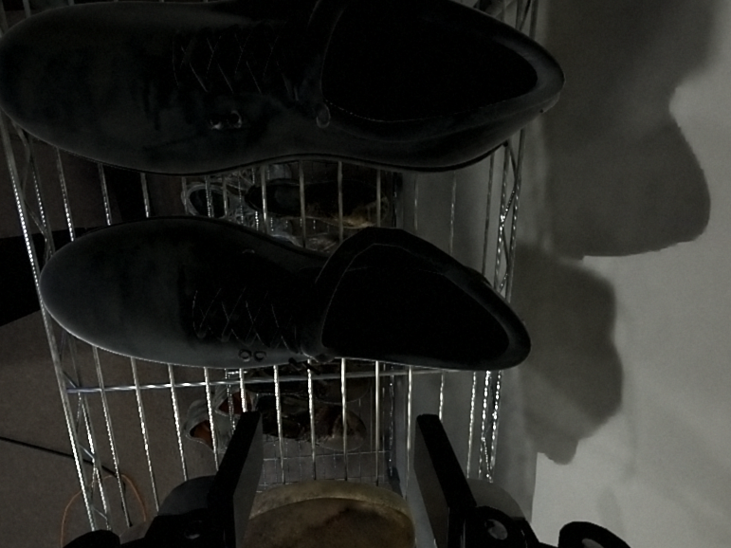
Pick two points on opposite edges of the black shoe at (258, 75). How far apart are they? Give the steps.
Real size ≈ 24.4 cm
Endpoints: (66, 5), (486, 158)
Size in pixels = sqrt((486 - 66)^2 + (158 - 5)^2) = 447 px
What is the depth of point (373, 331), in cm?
24.5
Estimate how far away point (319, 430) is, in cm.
70.6
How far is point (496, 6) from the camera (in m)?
0.284
